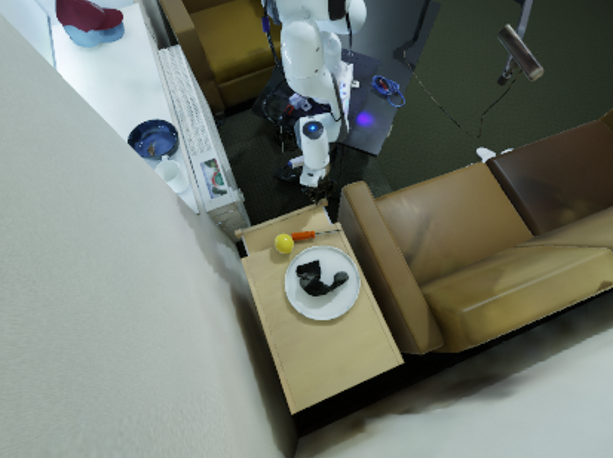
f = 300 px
The cap at (106,34): less than 0.7 metres from camera?
no
What's the distance to the bowl at (141,137) from the camera position in m? A rough figure will do.
It's about 1.3 metres away.
I'd like to know which is nearer the camera: the point at (496,159) or the white plate at (336,303).
The white plate at (336,303) is in front.
Calculate the distance from the bowl at (141,137) to the point at (477,332). Use m. A rough figure will do.
It comes to 1.4 metres.
In terms of distance to the camera, which is greater: the point at (463,196) or the point at (306,294)?
The point at (463,196), I'd say.
How far off is the point at (477,332) from whoever took this picture in m? A rough figure will do.
0.9 metres from the camera.
